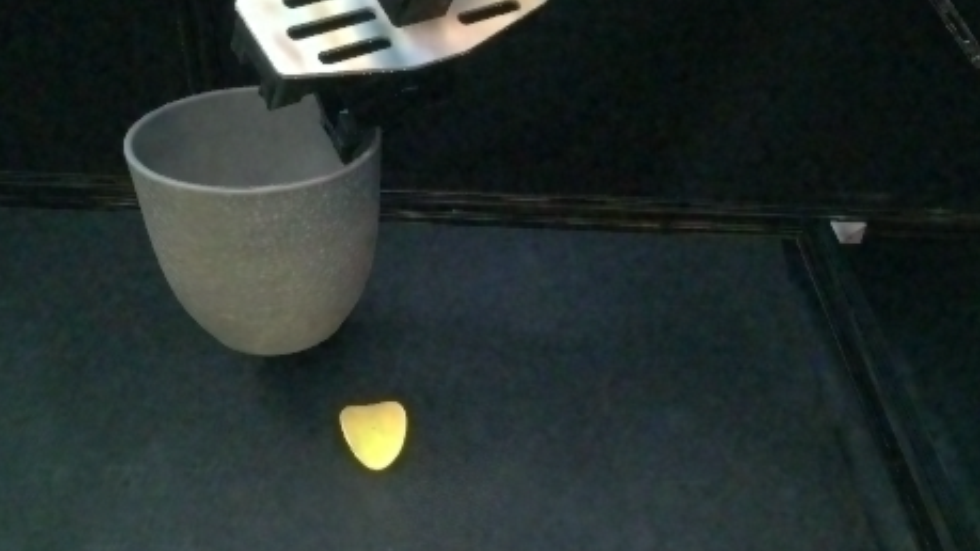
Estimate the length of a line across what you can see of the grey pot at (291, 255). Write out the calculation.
Real size ≈ 14.7 cm
Opposite edges: (253, 87), (253, 354)
Size in the image = 354 - 87 = 267 px
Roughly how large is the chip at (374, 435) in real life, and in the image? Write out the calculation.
Real size ≈ 3.2 cm
Opposite edges: (344, 435), (405, 435)
Size in the image = 405 - 344 = 61 px
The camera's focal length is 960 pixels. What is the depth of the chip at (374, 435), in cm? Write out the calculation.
Distance from the camera = focal length × real size / size in the image = 960 × 3.2 / 61 = 50.4 cm
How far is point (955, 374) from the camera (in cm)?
58.6
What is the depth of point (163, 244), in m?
0.463
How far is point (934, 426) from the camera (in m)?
0.548
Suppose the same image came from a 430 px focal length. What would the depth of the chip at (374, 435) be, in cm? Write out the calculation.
Distance from the camera = focal length × real size / size in the image = 430 × 3.2 / 61 = 22.6 cm
